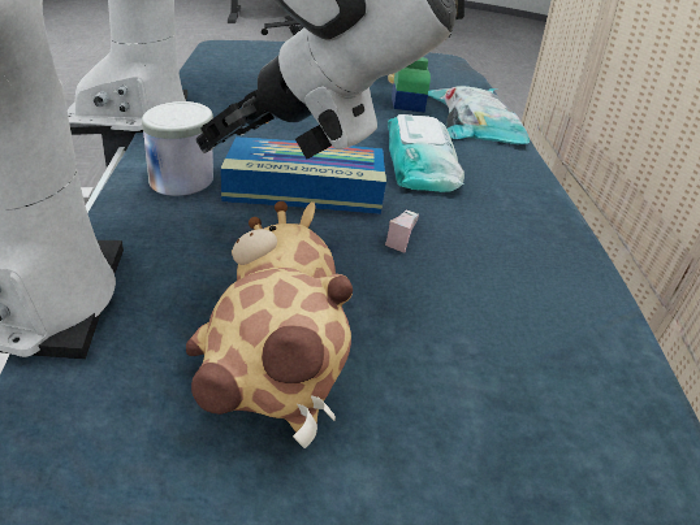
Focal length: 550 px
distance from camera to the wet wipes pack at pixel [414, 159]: 30.2 inches.
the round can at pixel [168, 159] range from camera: 26.3 inches.
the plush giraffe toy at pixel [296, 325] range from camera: 15.0 inches.
